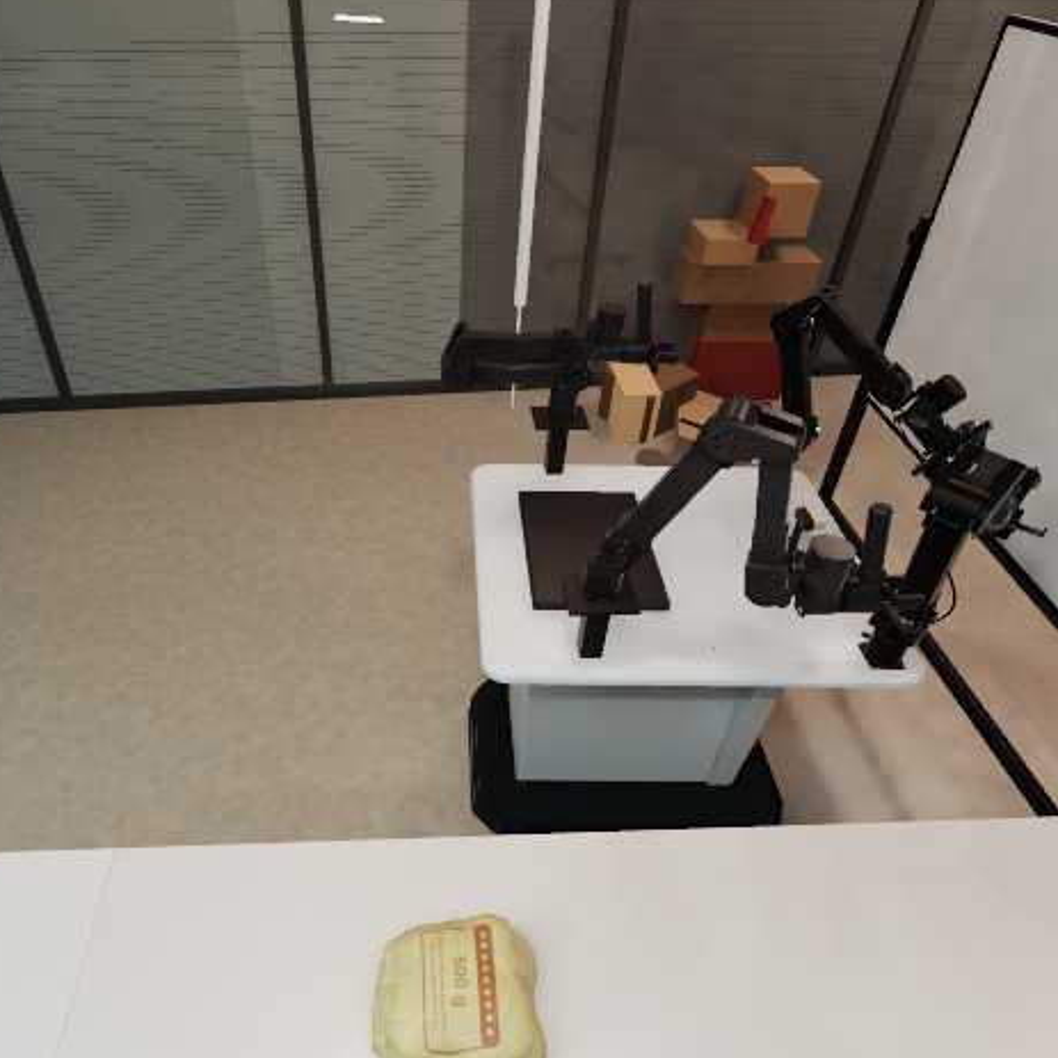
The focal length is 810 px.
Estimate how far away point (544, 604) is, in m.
1.518
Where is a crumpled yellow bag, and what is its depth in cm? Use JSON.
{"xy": [474, 974], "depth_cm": 91.9}
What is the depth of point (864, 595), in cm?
116.5
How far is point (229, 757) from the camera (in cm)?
216.7
